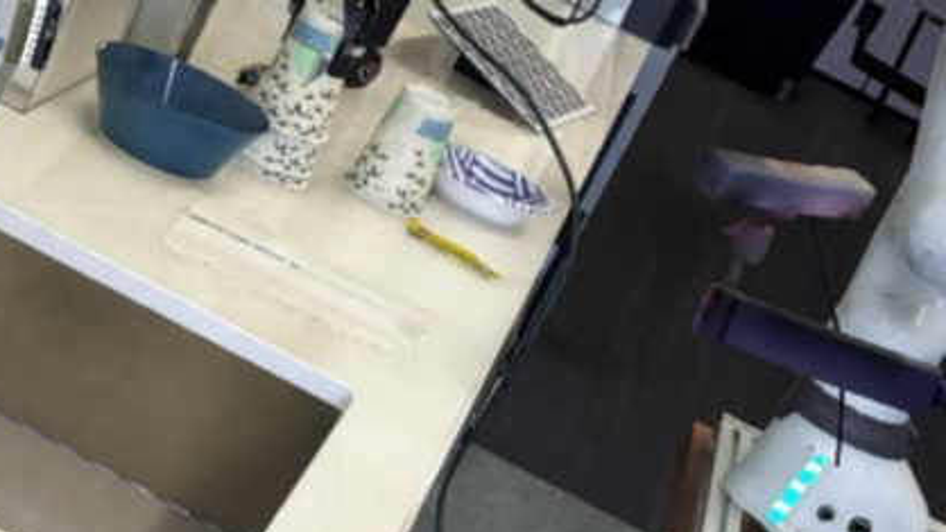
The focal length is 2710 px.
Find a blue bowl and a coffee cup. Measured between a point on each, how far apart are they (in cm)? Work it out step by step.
Blue bowl: at (159, 107), depth ≈ 241.4 cm
Coffee cup: at (399, 152), depth ≈ 266.8 cm
Gap across the image ≈ 23.1 cm
Depth gap = 266.8 - 241.4 = 25.4 cm
Straight-line distance = sqrt(gap across the image^2 + depth gap^2) = sqrt(23.1^2 + 25.4^2) = 34.3 cm
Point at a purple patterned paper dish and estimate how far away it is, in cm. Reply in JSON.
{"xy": [512, 195], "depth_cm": 289.2}
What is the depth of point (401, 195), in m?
2.681
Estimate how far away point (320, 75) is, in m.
2.562
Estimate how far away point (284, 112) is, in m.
2.571
